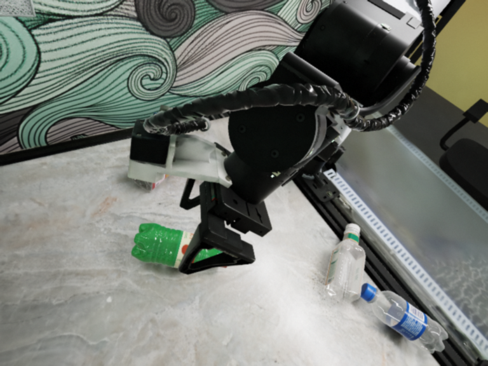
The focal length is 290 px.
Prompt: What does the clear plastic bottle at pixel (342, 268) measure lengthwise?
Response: 152 mm

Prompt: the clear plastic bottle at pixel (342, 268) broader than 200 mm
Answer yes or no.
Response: no

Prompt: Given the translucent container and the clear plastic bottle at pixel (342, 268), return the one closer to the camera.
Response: the translucent container

